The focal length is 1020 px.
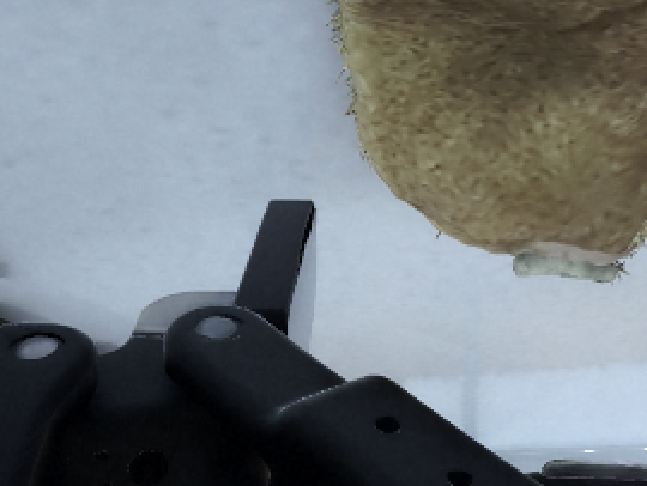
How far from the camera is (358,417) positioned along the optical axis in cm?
9.1

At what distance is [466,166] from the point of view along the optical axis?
209 millimetres

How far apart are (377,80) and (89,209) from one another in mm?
126

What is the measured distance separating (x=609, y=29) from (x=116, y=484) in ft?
0.346

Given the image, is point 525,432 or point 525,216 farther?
point 525,432

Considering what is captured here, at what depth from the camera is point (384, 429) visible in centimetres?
9.2

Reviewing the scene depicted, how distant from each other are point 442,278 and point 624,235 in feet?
0.372

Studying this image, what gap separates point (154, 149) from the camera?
0.835 ft

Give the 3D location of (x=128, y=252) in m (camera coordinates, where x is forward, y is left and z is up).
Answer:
(0.325, 0.061, -0.003)

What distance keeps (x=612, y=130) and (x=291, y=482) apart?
12.4 cm

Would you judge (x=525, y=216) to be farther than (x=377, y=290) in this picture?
No

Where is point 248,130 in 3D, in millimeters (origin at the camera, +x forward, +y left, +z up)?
(241, 18, 27)

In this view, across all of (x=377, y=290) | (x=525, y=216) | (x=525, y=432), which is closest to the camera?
(x=525, y=216)

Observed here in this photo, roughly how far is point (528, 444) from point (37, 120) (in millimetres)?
408

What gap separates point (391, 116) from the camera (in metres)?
0.203

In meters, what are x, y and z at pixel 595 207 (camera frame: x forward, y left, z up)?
(0.214, -0.058, 0.008)

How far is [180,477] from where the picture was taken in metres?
0.114

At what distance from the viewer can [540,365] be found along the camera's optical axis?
0.418 meters

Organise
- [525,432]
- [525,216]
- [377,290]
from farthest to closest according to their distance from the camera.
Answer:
1. [525,432]
2. [377,290]
3. [525,216]

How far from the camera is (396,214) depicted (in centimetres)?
28.1

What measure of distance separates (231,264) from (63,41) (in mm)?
129

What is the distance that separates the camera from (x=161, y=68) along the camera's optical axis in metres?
0.218
